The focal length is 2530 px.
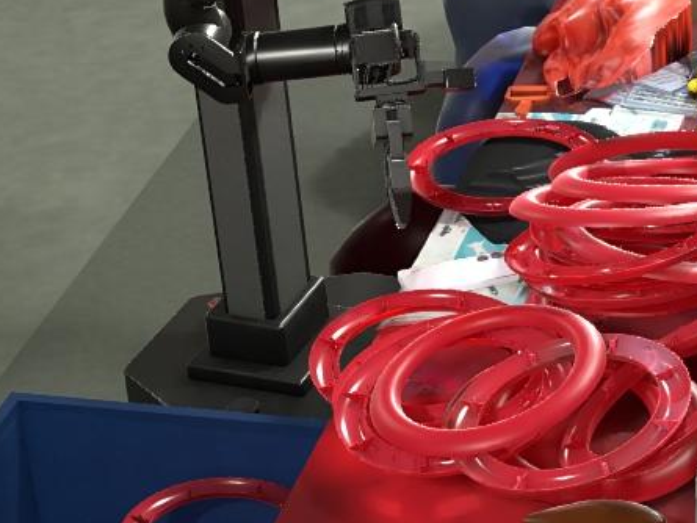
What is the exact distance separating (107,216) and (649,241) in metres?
2.121

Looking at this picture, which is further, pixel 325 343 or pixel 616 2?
pixel 616 2

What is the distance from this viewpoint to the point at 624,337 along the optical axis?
3.180 m

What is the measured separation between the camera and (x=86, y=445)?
4.056 metres

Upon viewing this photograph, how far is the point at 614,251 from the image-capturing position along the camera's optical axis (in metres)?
3.266

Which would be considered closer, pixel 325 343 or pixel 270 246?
pixel 325 343

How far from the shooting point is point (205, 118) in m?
4.072

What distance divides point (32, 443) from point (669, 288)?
1215 mm

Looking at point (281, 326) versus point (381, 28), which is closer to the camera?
point (381, 28)

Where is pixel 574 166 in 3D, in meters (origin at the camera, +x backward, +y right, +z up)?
(-3.524, 0.314, 0.132)

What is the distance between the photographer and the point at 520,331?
3.289m

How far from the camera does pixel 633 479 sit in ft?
10.104

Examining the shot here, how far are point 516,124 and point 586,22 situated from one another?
0.942 ft

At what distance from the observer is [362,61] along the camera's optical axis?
11.865 ft

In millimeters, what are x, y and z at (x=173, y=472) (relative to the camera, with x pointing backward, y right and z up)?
(-4030, -277, -333)

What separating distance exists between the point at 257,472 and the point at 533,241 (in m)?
0.750

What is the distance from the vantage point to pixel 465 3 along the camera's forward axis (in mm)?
5462
